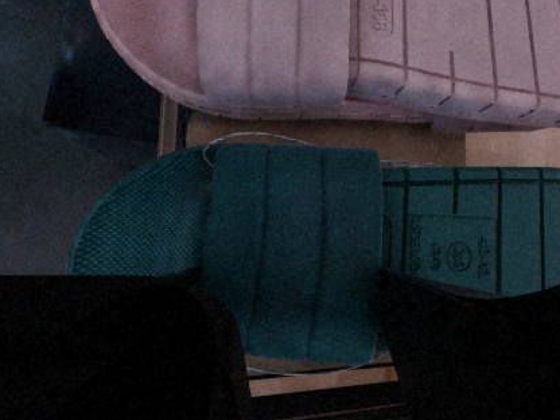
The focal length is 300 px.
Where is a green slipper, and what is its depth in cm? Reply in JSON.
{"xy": [288, 209], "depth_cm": 12.6}
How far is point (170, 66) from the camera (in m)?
0.165
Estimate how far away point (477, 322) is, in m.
0.061
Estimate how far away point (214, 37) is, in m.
0.139
